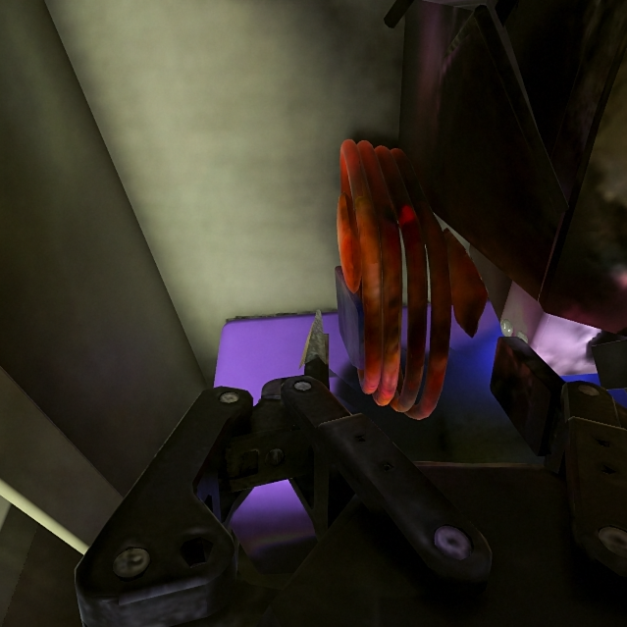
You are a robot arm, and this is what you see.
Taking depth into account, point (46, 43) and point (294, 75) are 11 cm apart.
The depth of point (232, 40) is 21 cm.
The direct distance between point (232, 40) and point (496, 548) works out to 22 cm.
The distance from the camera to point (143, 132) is 24 cm.
